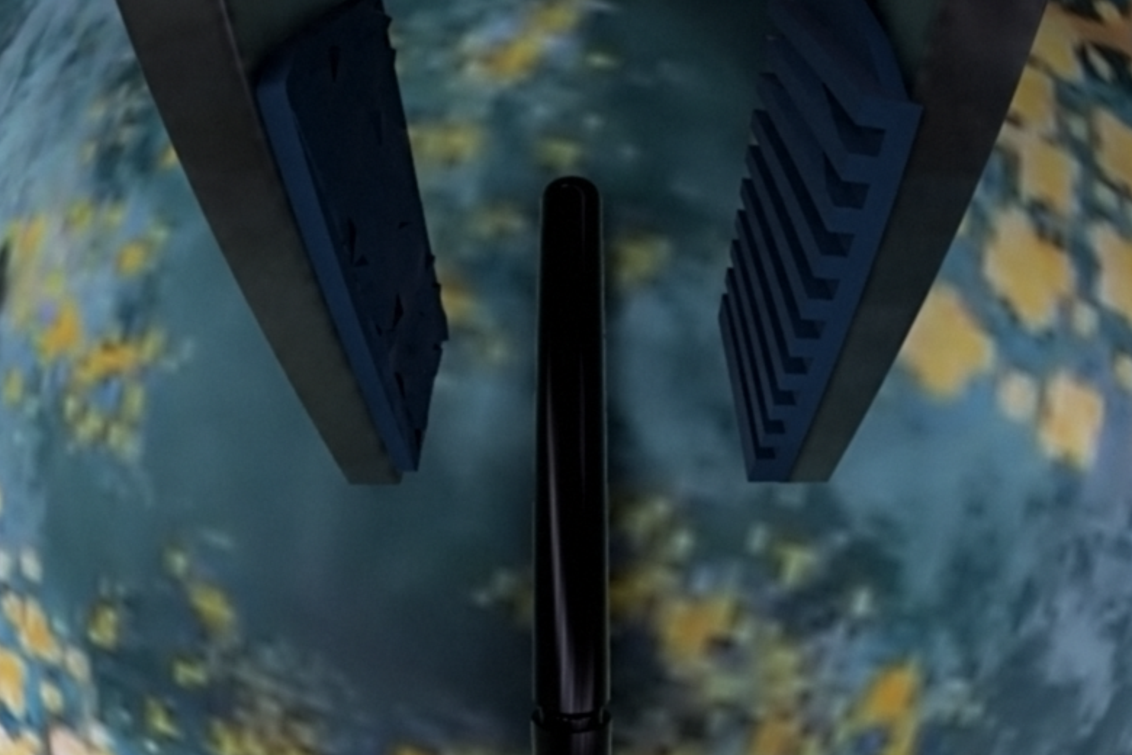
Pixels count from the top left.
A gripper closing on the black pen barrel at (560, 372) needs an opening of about 1 cm.
